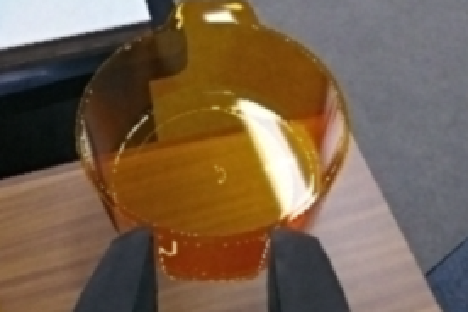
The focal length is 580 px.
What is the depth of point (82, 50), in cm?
29.9
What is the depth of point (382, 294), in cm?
19.5
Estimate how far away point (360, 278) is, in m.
0.198
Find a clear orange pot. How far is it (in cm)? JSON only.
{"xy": [226, 146], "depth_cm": 21.8}
